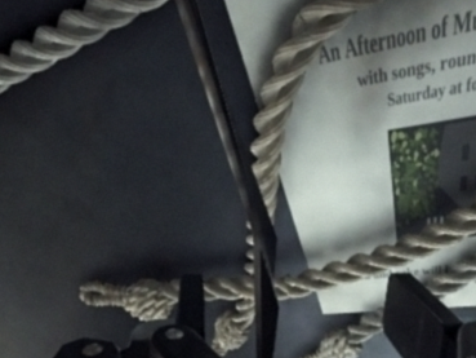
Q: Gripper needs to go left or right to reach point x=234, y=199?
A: left
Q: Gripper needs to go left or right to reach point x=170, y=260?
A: left
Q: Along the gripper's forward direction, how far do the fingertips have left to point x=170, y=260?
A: 8.2 cm
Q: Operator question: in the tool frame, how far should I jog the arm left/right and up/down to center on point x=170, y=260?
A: left by 4.6 cm, down by 2.0 cm
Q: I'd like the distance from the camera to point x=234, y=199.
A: 21.1 cm
